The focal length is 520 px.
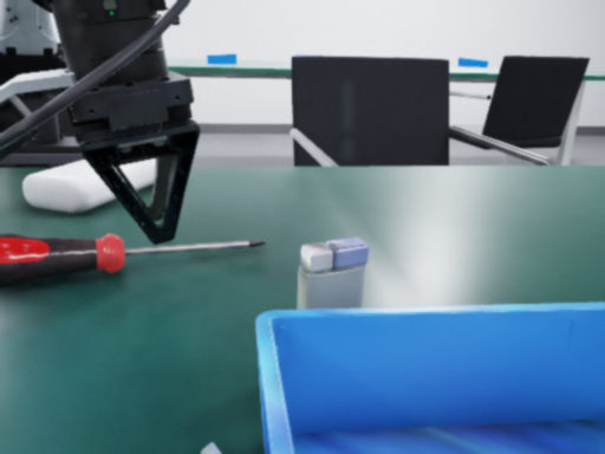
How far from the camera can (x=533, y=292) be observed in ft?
1.129

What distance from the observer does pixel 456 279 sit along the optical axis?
0.360m

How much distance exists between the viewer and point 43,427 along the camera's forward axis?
214mm

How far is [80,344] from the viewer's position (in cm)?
27.2

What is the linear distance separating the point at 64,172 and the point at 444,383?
40.6 centimetres

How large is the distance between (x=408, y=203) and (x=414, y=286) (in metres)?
0.192

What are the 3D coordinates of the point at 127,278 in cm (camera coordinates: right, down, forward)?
(-11.6, 3.4, 34.7)

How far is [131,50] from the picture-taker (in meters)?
0.217

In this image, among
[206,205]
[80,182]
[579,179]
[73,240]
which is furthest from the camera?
[579,179]

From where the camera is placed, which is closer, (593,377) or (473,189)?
(593,377)

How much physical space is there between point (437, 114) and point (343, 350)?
142.7 cm

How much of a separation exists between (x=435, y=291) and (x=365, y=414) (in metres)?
0.149

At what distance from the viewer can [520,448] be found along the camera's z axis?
205mm

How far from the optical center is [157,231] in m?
0.339

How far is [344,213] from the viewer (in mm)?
491

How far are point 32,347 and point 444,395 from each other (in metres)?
0.204

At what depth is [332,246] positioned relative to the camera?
0.767 ft

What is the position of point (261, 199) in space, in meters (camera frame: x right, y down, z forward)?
(-0.041, -0.028, 0.527)

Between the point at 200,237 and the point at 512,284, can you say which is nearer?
the point at 512,284

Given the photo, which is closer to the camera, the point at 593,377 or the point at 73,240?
the point at 593,377

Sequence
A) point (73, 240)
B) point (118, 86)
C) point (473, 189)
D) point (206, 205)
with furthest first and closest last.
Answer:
point (473, 189) > point (206, 205) > point (73, 240) > point (118, 86)

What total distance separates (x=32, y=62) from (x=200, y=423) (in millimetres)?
563

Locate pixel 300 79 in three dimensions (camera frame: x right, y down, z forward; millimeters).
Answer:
(-5, -393, 1399)
